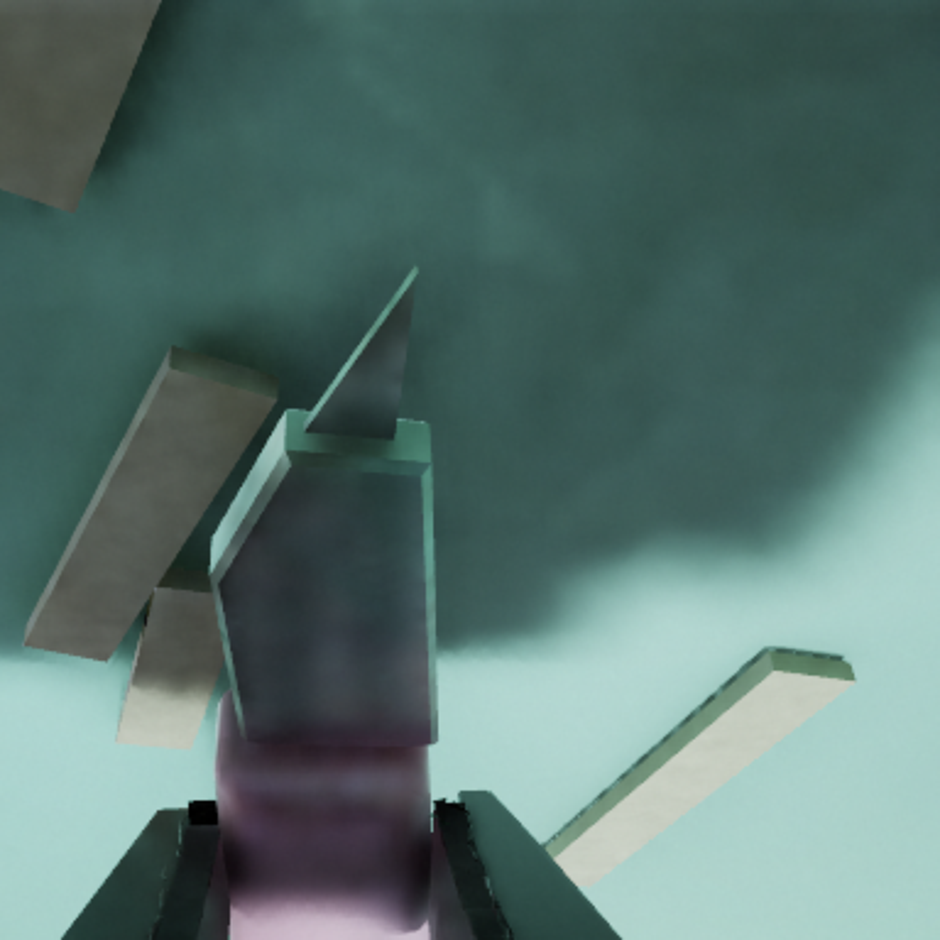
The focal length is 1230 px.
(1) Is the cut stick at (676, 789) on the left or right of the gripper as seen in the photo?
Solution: right
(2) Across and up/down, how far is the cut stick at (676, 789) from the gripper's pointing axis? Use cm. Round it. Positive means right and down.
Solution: (4, 2)
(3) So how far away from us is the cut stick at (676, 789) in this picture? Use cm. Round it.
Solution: 13
